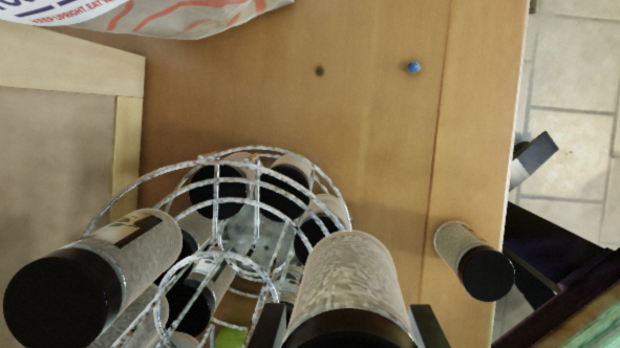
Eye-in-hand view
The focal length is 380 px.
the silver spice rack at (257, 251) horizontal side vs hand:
Left.
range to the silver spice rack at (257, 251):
391 millimetres.
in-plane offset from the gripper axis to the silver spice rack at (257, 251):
Left by 86 millimetres; down by 59 millimetres.
